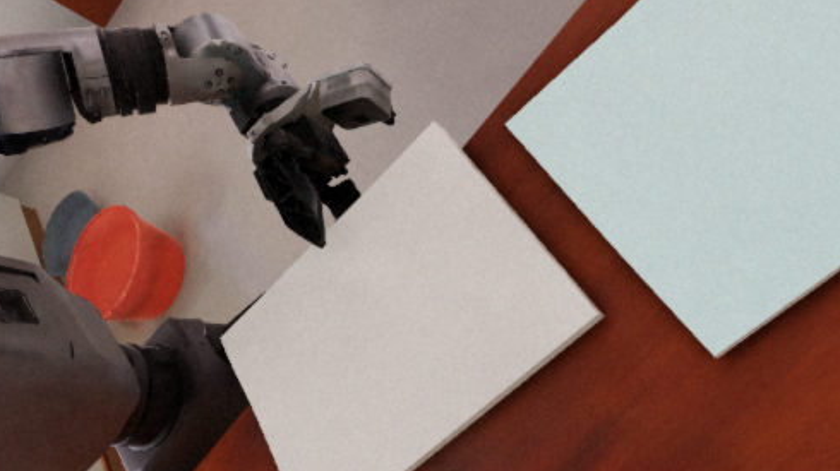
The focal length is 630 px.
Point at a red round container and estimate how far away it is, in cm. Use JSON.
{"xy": [126, 250], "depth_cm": 169.0}
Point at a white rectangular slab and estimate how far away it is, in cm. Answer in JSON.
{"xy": [444, 259], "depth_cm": 39.1}
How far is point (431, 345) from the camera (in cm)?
38.3
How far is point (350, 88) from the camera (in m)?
0.451
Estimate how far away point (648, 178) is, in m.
0.332
